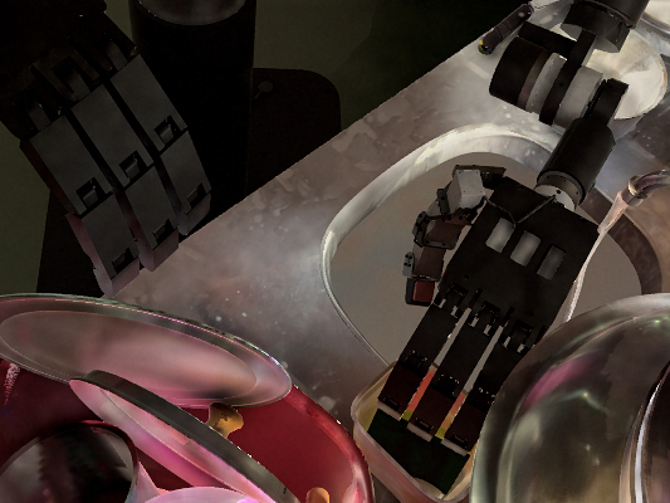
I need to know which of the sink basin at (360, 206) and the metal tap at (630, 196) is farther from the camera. the sink basin
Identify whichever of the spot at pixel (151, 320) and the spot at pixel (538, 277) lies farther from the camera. the spot at pixel (538, 277)
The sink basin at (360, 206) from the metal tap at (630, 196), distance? 41.9 centimetres
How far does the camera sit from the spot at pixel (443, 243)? 99.1 centimetres
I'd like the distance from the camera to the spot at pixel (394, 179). 123.5 centimetres
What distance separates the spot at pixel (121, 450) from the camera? 92.3 centimetres
